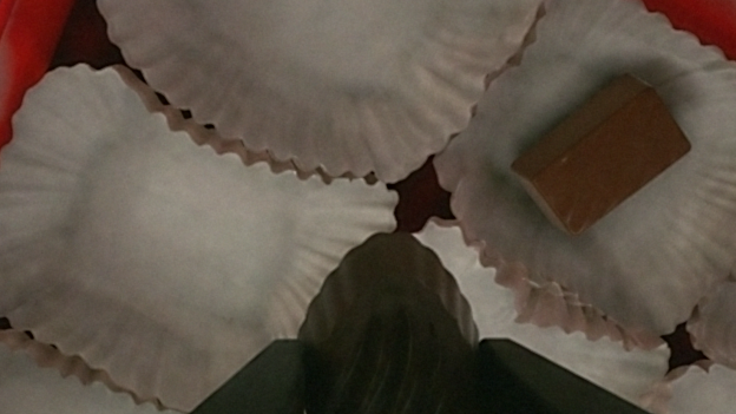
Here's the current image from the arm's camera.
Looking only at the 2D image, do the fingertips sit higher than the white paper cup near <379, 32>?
no
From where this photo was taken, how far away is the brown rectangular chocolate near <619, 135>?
17.6 cm
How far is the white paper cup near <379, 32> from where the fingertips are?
10.1 cm
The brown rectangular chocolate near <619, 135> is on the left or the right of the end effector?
right
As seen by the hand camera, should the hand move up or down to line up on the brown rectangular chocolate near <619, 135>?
up
